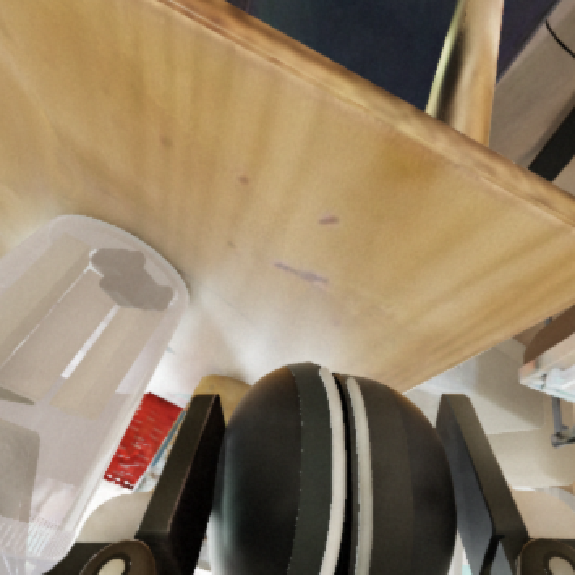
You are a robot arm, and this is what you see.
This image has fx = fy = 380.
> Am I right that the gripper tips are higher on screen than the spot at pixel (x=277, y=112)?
No
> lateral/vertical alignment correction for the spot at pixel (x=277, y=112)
Left by 2 centimetres; up by 8 centimetres
